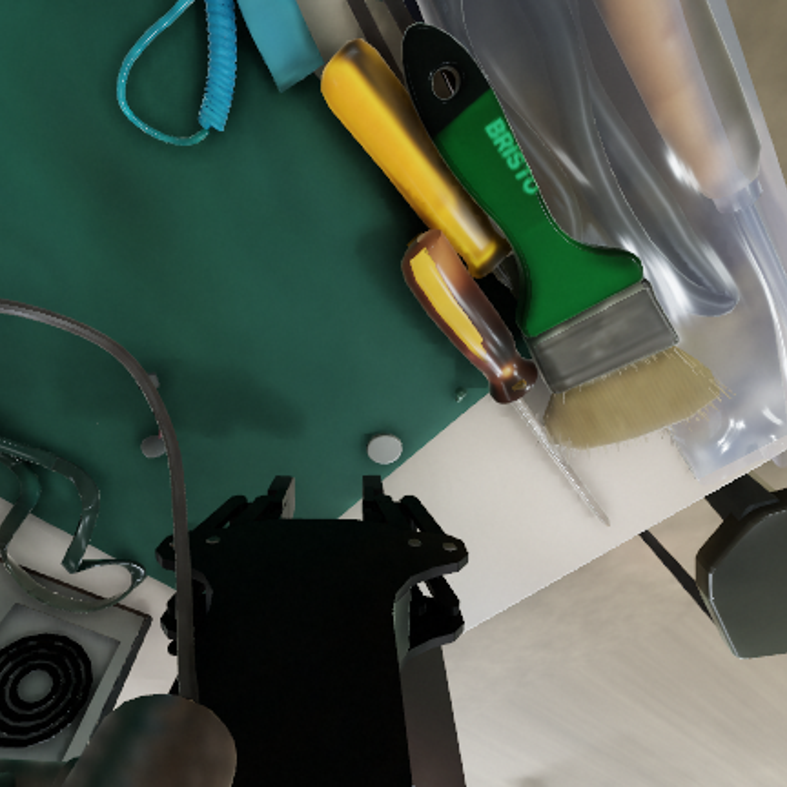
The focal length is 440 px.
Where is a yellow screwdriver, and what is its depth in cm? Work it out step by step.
Position in the image: (376, 126)
Edges: (335, 54), (511, 289)
Apparent span = √((511 − 335)² + (289 − 54)²) = 294 px
Real span ≈ 11.0 cm
Depth = focal length × real span ÷ apparent span = 440 × 11.0 ÷ 294 = 16.5 cm
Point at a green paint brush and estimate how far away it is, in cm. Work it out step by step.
Position in the image: (616, 317)
Edges: (401, 51), (647, 433)
Apparent span = √((647 − 401)² + (433 − 51)²) = 454 px
Real span ≈ 19.6 cm
Depth = focal length × real span ÷ apparent span = 440 × 19.6 ÷ 454 = 19.0 cm
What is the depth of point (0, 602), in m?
0.287
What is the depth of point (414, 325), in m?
0.219
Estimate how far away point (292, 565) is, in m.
0.120
